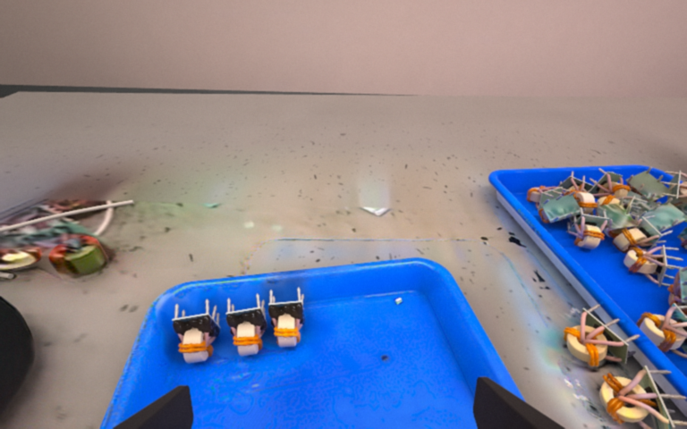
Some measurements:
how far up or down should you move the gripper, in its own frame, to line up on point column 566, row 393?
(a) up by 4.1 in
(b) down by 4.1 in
b
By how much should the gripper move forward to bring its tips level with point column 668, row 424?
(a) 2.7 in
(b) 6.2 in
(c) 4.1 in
a
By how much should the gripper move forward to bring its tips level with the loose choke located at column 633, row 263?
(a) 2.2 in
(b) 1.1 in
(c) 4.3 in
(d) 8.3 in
d
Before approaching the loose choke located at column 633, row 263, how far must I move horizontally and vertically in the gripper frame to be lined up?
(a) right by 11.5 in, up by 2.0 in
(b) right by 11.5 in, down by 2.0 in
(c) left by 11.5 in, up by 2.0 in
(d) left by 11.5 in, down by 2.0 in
b
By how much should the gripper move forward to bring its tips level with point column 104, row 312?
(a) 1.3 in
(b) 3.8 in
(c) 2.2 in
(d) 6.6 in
d
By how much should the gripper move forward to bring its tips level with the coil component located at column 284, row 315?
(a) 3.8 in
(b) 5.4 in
b
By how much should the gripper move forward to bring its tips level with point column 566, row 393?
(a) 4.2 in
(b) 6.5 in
a
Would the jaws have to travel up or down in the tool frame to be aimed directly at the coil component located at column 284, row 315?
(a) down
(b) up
a
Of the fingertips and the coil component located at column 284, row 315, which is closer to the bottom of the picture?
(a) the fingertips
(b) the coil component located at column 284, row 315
a
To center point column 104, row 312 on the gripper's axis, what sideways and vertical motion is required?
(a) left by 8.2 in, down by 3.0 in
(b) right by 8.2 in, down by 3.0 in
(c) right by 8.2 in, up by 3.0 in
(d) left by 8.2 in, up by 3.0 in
a
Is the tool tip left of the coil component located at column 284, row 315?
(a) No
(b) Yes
a
